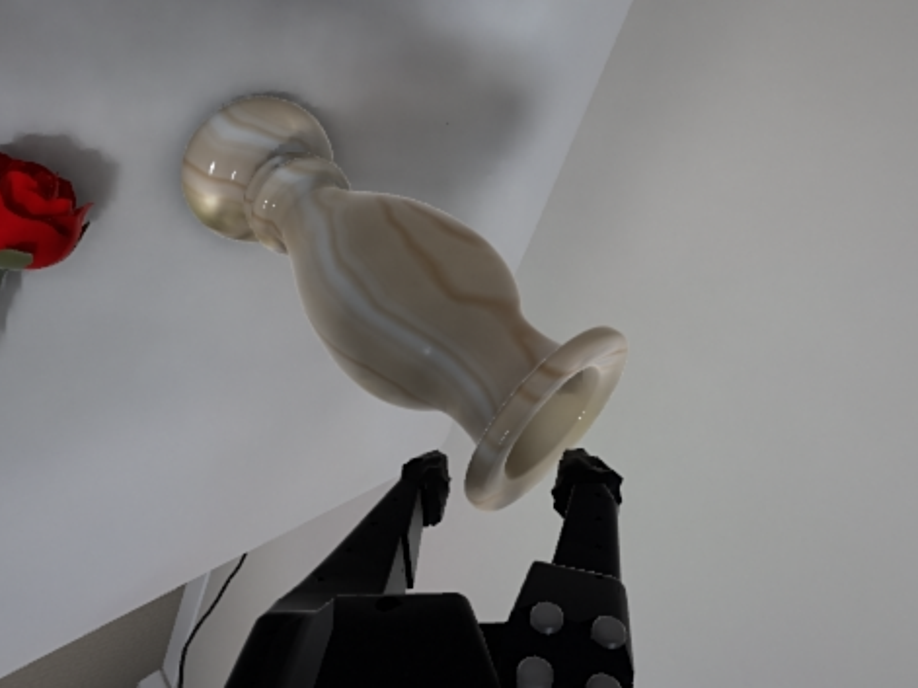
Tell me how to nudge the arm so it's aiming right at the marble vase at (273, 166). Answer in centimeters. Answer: 9.9 left; 8.2 up
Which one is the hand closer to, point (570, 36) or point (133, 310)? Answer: point (133, 310)
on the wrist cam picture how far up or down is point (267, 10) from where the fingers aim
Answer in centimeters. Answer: 14.5 up
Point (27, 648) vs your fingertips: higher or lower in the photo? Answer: lower
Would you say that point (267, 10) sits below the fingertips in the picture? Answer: no
